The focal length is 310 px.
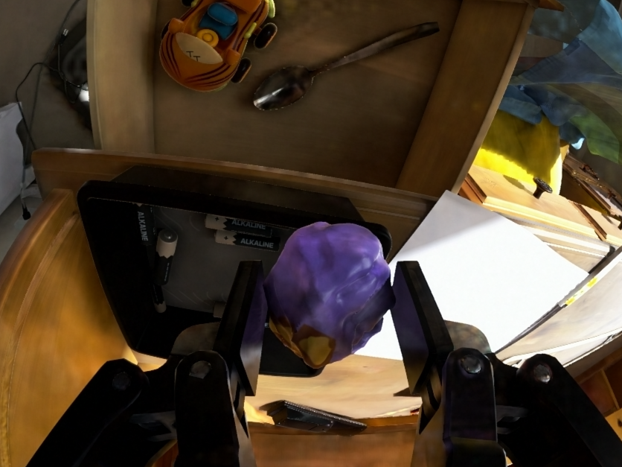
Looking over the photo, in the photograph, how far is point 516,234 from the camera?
0.737ft

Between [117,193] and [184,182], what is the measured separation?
4.1 centimetres

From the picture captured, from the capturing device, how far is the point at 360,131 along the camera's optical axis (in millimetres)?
343

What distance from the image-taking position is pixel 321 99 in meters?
0.317

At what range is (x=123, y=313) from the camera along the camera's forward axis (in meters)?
0.202

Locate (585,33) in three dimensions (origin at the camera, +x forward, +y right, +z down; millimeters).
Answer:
(120, 182, -135)

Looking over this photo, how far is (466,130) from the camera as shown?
9.54 inches

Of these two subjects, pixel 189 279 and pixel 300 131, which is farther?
pixel 300 131

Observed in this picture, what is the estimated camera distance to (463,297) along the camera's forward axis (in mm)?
276

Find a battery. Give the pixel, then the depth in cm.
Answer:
(146, 214), 18.3 cm

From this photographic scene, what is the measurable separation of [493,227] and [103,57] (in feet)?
1.106

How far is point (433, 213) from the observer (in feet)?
0.684

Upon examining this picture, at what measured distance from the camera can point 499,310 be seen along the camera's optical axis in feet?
0.978

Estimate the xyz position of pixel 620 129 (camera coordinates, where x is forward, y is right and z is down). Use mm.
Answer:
(314, 513, -175)

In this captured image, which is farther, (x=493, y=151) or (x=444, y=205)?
(x=493, y=151)

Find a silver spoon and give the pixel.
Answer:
(274, 96)

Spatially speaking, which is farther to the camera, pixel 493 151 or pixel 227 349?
pixel 493 151

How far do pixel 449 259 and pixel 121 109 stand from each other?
0.319 metres

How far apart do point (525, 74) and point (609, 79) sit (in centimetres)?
7.9

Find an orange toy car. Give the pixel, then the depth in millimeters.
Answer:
(215, 14), 208 millimeters
